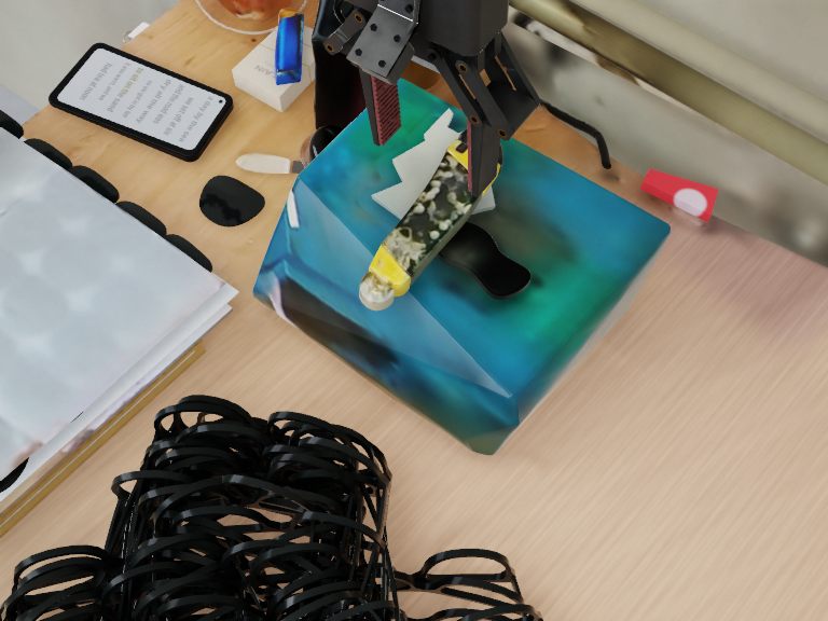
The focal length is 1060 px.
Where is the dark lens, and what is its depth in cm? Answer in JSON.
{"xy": [218, 195], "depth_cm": 93.2}
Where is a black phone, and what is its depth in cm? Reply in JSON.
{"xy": [165, 96], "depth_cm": 98.2}
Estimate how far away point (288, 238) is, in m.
0.82
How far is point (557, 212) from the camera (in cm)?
79.6
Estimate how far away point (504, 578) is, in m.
0.74
